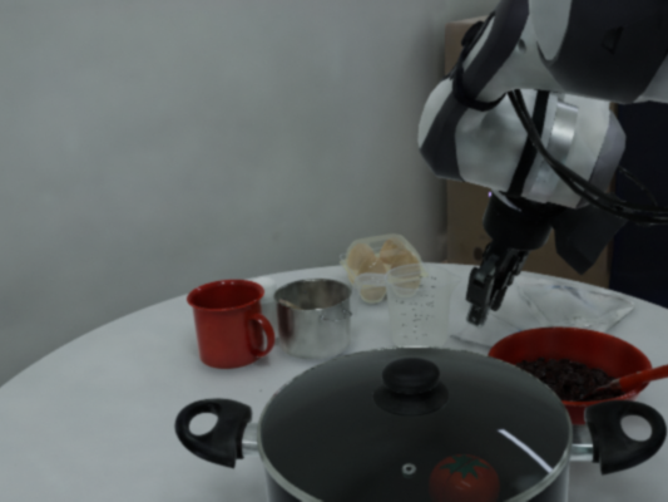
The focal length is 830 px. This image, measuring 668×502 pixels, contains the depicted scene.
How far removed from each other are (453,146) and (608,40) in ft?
1.264

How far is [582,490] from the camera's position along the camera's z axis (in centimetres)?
73.9

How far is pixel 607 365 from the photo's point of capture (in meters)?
0.884

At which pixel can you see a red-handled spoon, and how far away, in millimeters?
(656, 374), 770 millimeters

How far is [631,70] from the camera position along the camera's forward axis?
0.349m

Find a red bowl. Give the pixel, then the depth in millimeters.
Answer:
(582, 344), 903 millimeters

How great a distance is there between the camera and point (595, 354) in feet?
2.936

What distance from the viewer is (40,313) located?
1.249 metres

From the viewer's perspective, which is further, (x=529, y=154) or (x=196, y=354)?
(x=196, y=354)

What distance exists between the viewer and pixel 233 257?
4.791 ft

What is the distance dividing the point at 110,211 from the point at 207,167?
181 millimetres

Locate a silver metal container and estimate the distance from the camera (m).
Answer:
[303, 331], 0.981 m

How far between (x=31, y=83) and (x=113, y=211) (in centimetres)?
22.6

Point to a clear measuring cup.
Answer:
(427, 290)

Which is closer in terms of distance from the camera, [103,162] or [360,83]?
[103,162]

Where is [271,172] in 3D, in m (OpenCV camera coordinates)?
(-0.110, -0.138, 1.471)

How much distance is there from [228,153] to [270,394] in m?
0.584

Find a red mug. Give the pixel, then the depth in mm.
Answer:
[241, 330], 969 mm

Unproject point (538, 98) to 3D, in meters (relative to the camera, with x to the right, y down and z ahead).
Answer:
(0.179, -0.133, 0.727)

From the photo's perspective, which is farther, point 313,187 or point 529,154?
point 313,187

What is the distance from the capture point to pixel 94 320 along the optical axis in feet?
4.300

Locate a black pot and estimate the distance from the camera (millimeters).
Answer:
[603, 432], 636 millimeters

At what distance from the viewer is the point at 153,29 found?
1.261 metres
